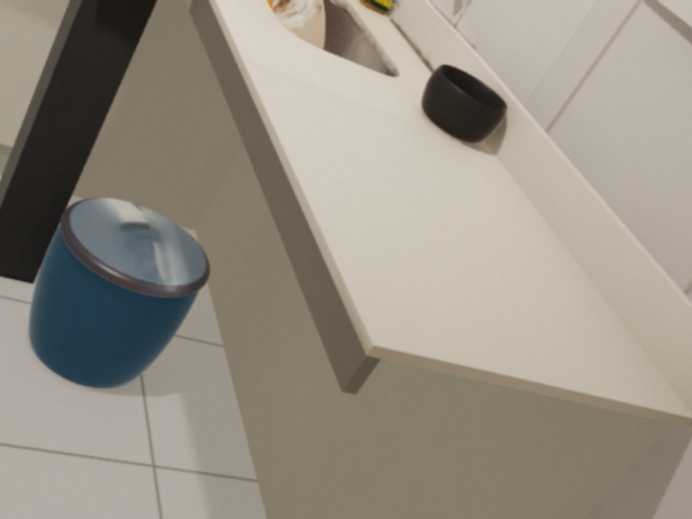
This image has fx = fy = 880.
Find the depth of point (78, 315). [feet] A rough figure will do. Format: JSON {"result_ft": 6}
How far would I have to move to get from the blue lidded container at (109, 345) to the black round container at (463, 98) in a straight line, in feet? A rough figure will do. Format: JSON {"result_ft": 3}
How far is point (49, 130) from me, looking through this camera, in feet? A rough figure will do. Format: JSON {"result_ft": 7}
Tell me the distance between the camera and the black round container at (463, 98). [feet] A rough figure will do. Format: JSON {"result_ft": 5}
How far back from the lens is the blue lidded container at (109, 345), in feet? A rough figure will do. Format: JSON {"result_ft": 6}
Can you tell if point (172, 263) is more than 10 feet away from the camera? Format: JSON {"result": false}
